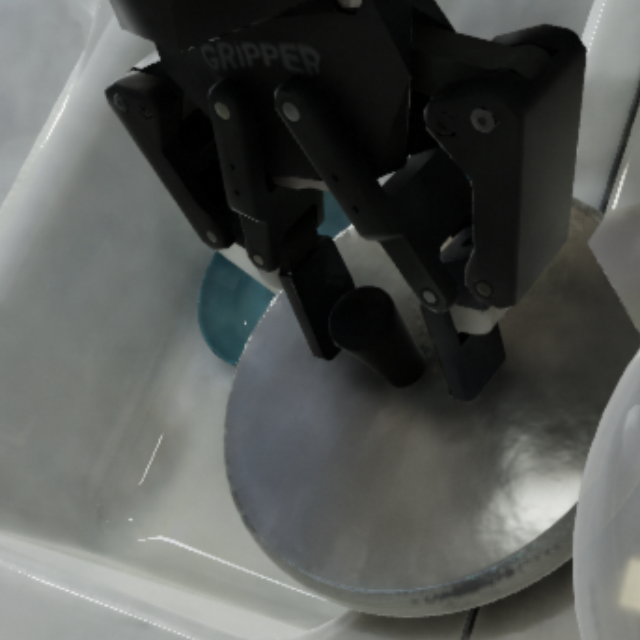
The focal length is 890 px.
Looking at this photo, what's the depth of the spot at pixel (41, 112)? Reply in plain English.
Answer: Depth: 87.2 centimeters.
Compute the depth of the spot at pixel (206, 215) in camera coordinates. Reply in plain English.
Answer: Its depth is about 27.5 centimeters.
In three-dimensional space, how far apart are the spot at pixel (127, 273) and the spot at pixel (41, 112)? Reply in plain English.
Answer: Somewhere around 31.3 centimeters.
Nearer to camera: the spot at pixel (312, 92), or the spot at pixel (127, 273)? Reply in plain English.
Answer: That would be the spot at pixel (312, 92).
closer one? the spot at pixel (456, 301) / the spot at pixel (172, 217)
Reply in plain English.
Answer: The spot at pixel (456, 301) is closest.
